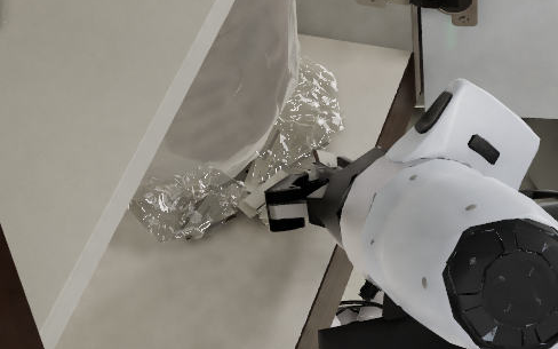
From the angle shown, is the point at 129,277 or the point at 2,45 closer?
the point at 2,45

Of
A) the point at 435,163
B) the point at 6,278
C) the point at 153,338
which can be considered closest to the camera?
the point at 6,278

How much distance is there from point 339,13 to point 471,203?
48.4cm

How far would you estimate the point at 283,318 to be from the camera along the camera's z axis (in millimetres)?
1066

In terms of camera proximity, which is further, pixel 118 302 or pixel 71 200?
pixel 118 302

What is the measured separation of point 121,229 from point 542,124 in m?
0.872

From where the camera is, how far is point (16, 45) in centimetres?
80.7

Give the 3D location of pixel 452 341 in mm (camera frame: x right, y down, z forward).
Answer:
(89, 85, 787)

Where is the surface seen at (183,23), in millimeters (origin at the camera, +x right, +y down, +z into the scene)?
(-50, -79, 806)

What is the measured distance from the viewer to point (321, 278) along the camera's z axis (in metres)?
1.087

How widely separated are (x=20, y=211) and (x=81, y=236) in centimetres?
3.6

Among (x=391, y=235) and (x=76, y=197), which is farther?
(x=391, y=235)

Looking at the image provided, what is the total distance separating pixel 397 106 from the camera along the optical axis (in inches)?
47.73

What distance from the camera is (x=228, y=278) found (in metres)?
1.095

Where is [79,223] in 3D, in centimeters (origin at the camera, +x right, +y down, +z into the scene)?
(-9.3, 2.3, 71.8)

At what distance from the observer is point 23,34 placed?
2.665 feet

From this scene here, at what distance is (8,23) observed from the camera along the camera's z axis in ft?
2.689

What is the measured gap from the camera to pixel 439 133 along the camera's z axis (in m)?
0.885

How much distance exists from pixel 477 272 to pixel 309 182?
0.301 m

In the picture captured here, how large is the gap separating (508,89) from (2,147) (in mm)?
573

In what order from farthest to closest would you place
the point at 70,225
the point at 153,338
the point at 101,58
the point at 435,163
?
the point at 153,338 → the point at 435,163 → the point at 101,58 → the point at 70,225

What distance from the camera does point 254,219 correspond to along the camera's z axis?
113.1 centimetres

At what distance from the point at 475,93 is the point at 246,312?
266mm
